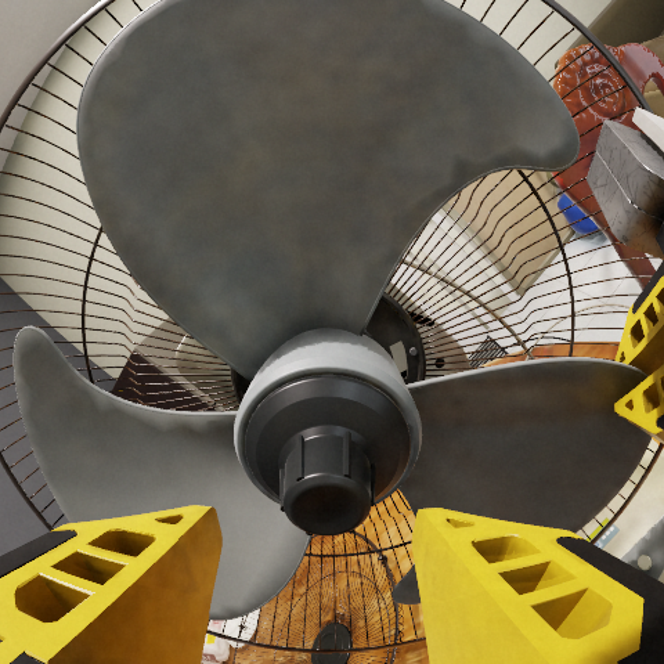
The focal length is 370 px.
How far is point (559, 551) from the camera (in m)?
0.047
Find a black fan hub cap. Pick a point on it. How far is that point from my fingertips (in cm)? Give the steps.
Where the fingertips would meet: at (316, 528), depth ≈ 8.1 cm
Black fan hub cap: at (335, 450), depth ≈ 10.0 cm
Ahead = object depth − fingertip depth = 10.0 − 8.1 = 1.9 cm
Right of the fingertips ≈ 0.5 cm
Down from the fingertips ≈ -1.5 cm
Distance = √(ahead² + right² + down²) = √(1.9² + 0.5² + (-1.5)²) = 2.5 cm
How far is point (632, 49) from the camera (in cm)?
36.8
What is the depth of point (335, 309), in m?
0.146
